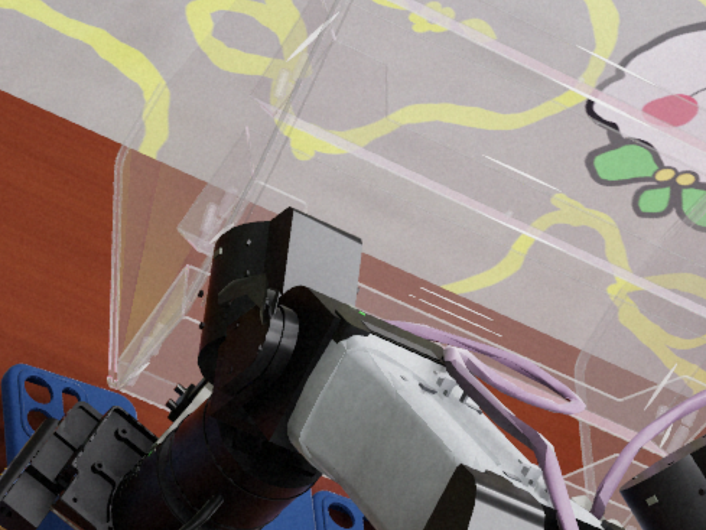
Operator: Estimate the camera's range to the spot at pixel column 329, row 309.
[a] 0.85 meters
[b] 1.45 meters
[c] 2.47 meters
[d] 0.50 meters
Robot: b
Operator: What's the camera depth reading for the spot at pixel column 458, row 468?
[a] 2.32 meters
[b] 1.27 meters
[c] 0.70 meters
Robot: b
Operator: Of the two, the spot at pixel column 537, row 477 and the spot at pixel column 279, row 217, which one is farther back?
[a] the spot at pixel column 279, row 217
[b] the spot at pixel column 537, row 477
Robot: a
Operator: Measure how far the spot at pixel column 329, row 309 and the spot at pixel column 223, row 262 are from each other.
[a] 0.14 meters
[b] 0.25 meters
[c] 0.07 meters
[d] 0.04 meters
Robot: a
Operator: Estimate the true distance between the spot at pixel column 458, row 468 and the spot at pixel column 217, row 306.
[a] 0.31 meters
[b] 0.15 meters
Robot: a
Operator: Tell me the distance between the camera and the spot at pixel column 217, row 306.
[a] 1.11 meters
[b] 1.56 meters
[c] 0.79 meters
[d] 2.20 meters
Robot: b
